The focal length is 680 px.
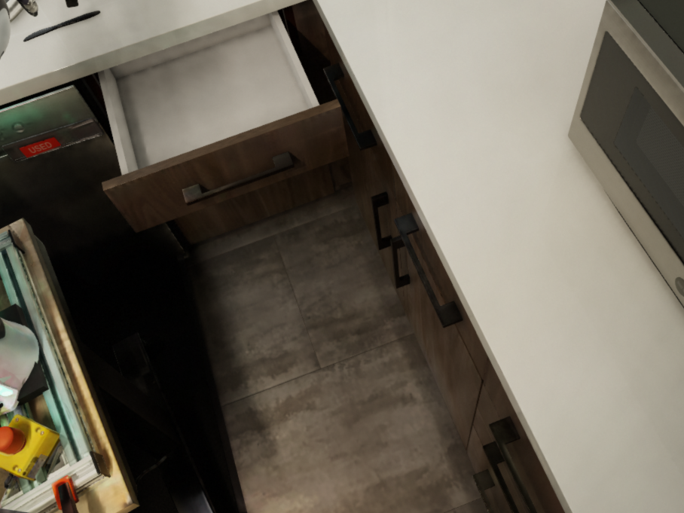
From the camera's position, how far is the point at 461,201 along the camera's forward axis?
1070 millimetres

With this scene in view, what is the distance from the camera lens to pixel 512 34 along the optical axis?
121.7 centimetres

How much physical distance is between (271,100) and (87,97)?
1.256 feet

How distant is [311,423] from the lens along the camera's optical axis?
1809mm

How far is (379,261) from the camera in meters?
2.01

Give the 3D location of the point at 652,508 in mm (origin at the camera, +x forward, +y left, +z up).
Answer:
(841, -382, -310)

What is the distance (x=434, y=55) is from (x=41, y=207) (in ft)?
3.28

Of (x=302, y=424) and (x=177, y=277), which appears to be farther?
(x=177, y=277)

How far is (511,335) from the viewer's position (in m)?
0.96

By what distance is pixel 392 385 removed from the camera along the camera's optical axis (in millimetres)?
1832

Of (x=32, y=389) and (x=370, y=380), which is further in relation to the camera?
(x=370, y=380)

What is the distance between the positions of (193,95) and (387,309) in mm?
832

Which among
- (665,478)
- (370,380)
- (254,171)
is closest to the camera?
(665,478)

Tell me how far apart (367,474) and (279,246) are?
28.35 inches

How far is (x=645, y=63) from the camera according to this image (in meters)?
0.81

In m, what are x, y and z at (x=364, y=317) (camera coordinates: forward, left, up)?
(1.931, -0.063, -0.173)

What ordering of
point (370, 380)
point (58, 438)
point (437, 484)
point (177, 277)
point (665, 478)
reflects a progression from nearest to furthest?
point (665, 478)
point (58, 438)
point (437, 484)
point (370, 380)
point (177, 277)

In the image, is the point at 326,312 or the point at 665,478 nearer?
the point at 665,478

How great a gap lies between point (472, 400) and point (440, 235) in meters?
0.40

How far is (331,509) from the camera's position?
1705mm

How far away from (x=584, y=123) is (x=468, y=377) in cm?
49.8

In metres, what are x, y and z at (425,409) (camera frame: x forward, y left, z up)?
(1.793, -0.219, -0.402)

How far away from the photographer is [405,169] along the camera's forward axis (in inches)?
43.66
